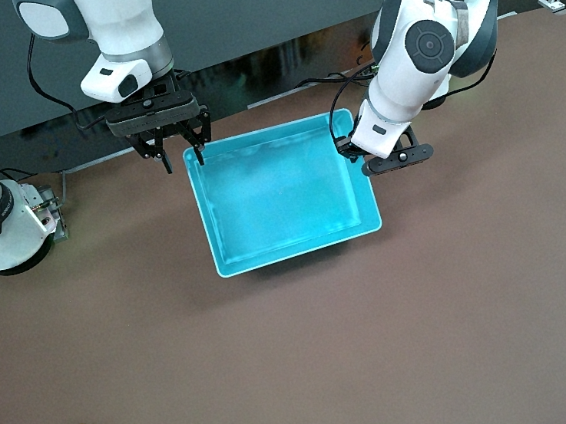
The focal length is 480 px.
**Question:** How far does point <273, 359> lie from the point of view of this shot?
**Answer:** 0.891 m.

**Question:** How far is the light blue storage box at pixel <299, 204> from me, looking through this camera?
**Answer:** 0.992 m.

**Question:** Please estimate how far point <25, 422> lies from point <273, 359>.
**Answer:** 0.435 m.

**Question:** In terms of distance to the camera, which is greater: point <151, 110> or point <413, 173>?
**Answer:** Point <413, 173>.

